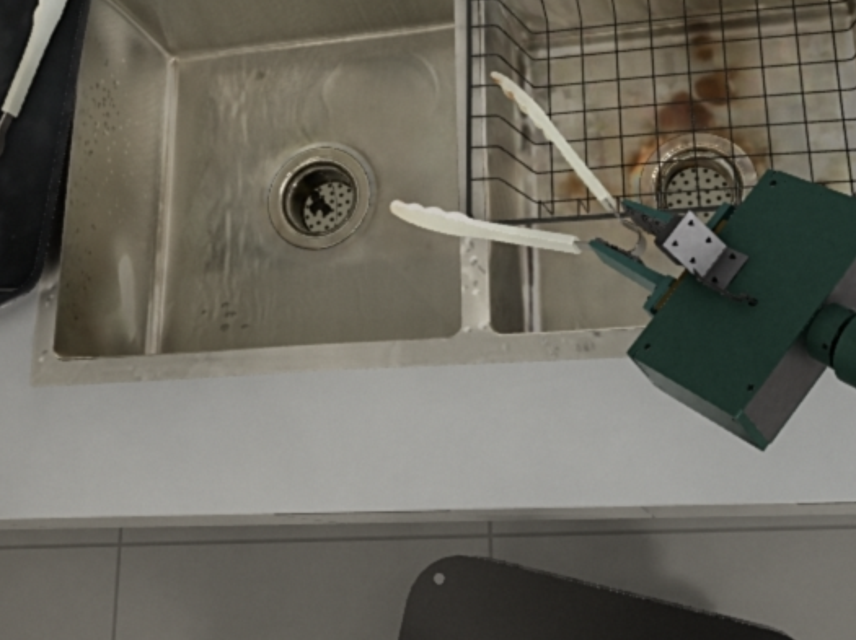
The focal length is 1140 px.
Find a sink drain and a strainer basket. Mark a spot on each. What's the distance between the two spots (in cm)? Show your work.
Sink drain: at (276, 210), depth ≈ 118.8 cm
Strainer basket: at (335, 183), depth ≈ 123.3 cm
Difference in the image plane ≈ 6.5 cm
Depth difference = 123.3 − 118.8 = 4.5 cm
Total distance = √(difference in the image plane² + depth difference²) = √(6.5² + 4.5²) = 7.9 cm
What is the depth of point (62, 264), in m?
1.025
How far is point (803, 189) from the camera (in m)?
0.688
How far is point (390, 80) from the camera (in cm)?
120.1
